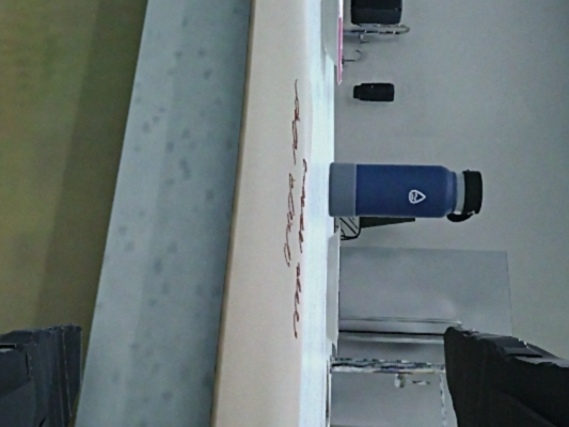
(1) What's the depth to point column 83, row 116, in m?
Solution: 0.227 m
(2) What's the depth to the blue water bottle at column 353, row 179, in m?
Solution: 1.196 m
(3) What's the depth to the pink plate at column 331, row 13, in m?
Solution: 0.693 m
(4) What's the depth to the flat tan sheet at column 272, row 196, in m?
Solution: 0.204 m
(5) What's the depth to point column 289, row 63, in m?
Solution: 0.241 m
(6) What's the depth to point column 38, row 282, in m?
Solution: 0.204 m
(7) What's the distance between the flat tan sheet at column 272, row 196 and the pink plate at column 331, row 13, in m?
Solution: 0.524 m
